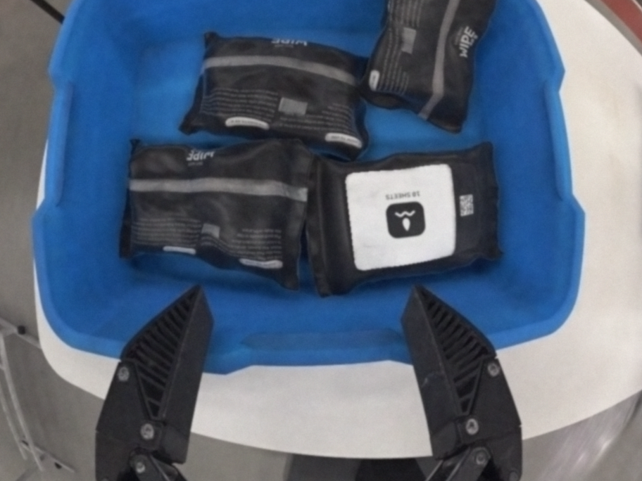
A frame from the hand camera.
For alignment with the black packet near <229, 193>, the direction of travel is left.
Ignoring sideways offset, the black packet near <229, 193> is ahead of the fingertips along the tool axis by 31 mm.
